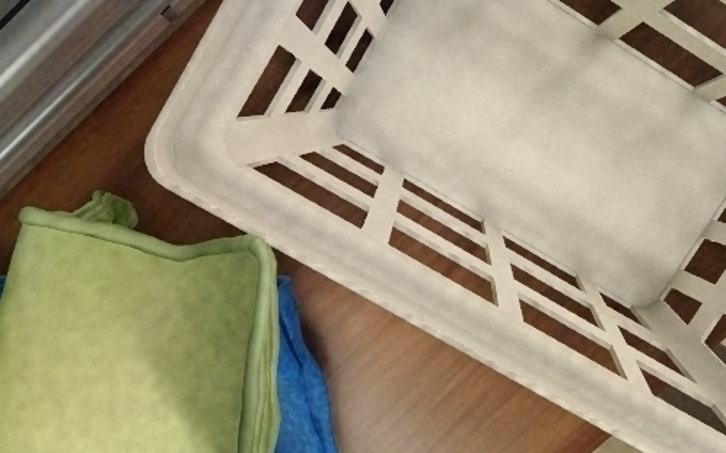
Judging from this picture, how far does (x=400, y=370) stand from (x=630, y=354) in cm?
6.5

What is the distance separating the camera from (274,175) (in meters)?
0.158

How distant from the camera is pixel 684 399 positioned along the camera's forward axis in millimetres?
264

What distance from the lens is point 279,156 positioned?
0.392 ft

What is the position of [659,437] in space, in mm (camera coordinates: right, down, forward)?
(58, 41, 112)

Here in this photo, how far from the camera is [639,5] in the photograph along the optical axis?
133mm

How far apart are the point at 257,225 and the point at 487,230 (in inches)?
2.85

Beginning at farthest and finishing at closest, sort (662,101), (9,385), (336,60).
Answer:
(662,101) → (336,60) → (9,385)

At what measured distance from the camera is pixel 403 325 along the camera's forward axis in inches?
6.50

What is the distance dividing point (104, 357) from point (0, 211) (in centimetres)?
8.8

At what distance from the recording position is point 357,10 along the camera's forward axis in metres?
0.127

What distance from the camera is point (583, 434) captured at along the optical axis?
17.1 centimetres

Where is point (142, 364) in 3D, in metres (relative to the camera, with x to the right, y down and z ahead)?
(-0.036, 0.023, 0.096)

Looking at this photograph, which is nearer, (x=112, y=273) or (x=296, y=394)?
(x=112, y=273)

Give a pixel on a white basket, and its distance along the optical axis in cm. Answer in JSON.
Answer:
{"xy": [580, 143], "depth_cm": 15.5}

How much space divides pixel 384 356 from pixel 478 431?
3.7 cm

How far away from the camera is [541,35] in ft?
0.493

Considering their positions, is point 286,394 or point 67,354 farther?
point 286,394
